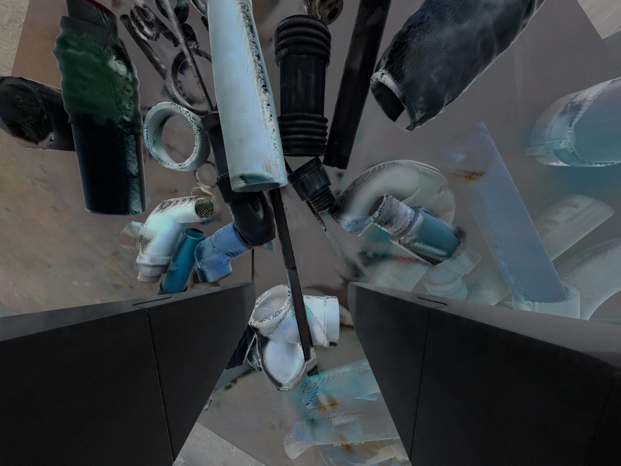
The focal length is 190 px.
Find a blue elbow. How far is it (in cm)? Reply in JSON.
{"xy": [224, 239], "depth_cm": 15.8}
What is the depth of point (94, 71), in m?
0.121
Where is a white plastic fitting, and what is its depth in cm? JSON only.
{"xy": [153, 254], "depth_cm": 16.9}
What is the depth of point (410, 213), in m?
0.117
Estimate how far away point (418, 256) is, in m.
0.123
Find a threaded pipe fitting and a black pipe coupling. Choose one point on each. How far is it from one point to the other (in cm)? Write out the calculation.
Threaded pipe fitting: pixel (406, 232), depth ≈ 11.6 cm
Black pipe coupling: pixel (305, 54), depth ≈ 11.5 cm
Gap across the image ≈ 12.2 cm
Depth gap = 11.6 - 11.5 = 0.1 cm
Straight-line distance = √(gap across the image² + depth gap²) = √(12.2² + 0.1²) = 12.2 cm
